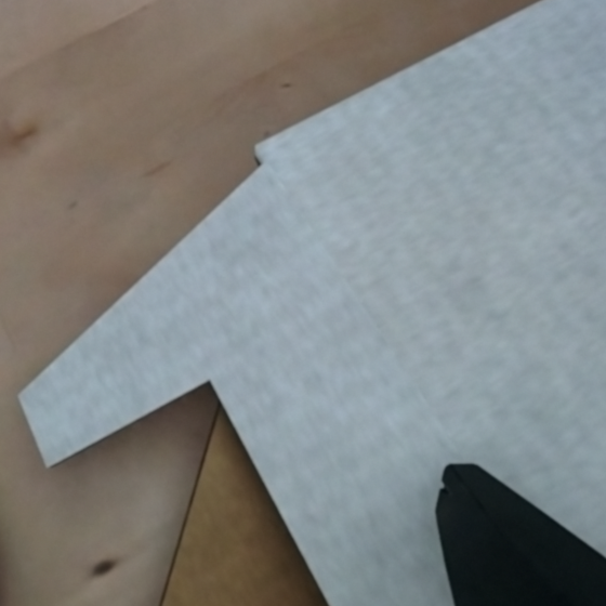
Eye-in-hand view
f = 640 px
For the arm to point straight at the point at column 307, row 558, its up/down shift in the gripper's own frame is 27 millimeters down.
To reach the point at column 307, row 558, the hand has to go right.
The TCP reaches the point at column 294, row 207 after a tool-frame translation of 23 millimeters right, 27 millimeters up and 52 millimeters forward.
Measured along the approach axis, the fingertips are short of the point at column 307, row 558 by 13 millimeters.
